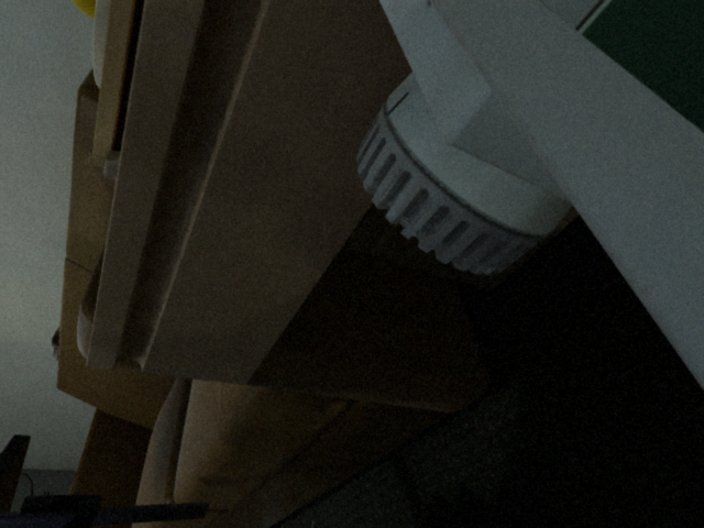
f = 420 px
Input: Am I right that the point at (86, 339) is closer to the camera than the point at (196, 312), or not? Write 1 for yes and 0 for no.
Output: 0
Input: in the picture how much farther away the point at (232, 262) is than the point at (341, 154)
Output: 0.052 m
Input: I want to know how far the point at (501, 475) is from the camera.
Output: 0.732 m
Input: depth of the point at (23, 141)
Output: 1.220 m
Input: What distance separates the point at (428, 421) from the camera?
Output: 0.811 m
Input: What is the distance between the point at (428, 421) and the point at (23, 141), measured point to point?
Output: 1.358 m
